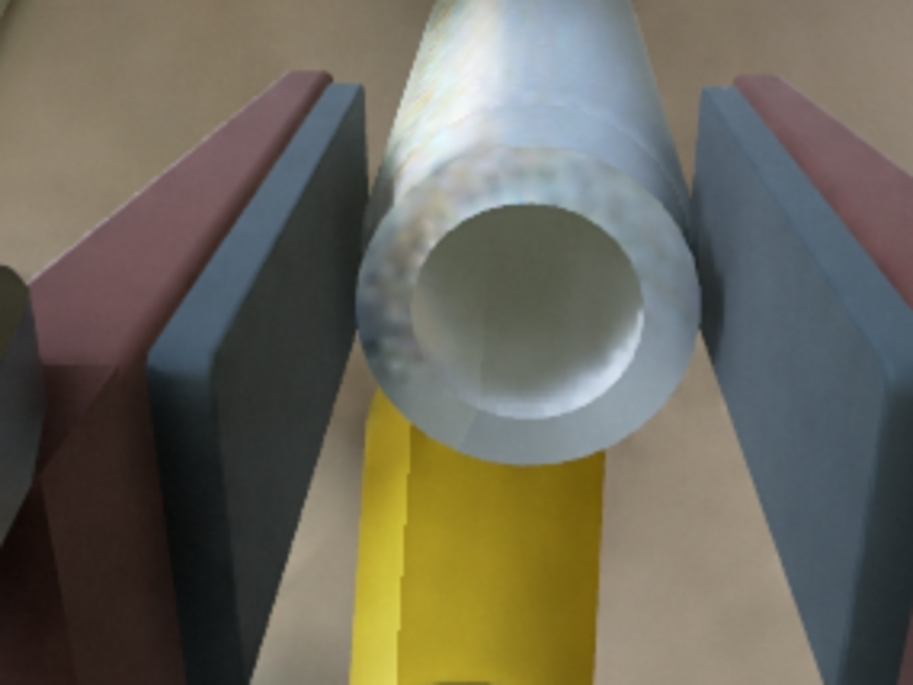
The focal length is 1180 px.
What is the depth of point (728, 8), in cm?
22.6
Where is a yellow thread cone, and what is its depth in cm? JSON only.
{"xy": [466, 619], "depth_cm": 17.5}
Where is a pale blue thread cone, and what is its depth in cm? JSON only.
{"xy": [578, 187], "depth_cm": 8.8}
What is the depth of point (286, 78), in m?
0.103
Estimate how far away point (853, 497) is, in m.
0.057
